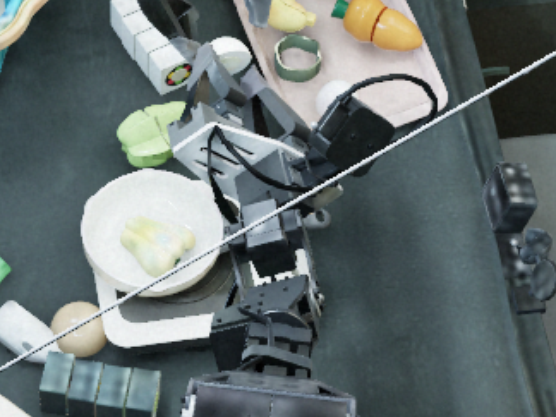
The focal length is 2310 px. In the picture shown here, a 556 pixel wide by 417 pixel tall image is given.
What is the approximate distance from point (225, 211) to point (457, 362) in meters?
0.302

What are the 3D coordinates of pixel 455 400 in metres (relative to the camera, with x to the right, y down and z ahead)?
(0.146, 0.158, 1.902)

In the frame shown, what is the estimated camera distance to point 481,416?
1895 mm

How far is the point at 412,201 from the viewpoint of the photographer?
6.597 ft

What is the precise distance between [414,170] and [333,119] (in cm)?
40.8

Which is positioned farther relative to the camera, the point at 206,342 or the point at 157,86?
the point at 157,86

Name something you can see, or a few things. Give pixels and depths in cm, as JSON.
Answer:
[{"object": "toy food", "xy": [143, 242], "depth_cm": 190.7}]

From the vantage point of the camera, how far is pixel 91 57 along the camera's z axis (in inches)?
81.94

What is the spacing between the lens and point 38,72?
206.8cm

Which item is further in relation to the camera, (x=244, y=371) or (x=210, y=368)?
(x=210, y=368)

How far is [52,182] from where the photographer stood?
78.83 inches

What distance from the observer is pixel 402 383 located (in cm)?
190.8

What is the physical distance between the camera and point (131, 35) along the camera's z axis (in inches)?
80.94

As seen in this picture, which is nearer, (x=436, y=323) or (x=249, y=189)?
(x=249, y=189)

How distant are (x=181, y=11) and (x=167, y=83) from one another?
0.206 metres

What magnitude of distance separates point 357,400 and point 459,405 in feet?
0.273

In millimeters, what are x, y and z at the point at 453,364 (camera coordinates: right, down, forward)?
(146, 129, 1921)

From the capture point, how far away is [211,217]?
1929 mm
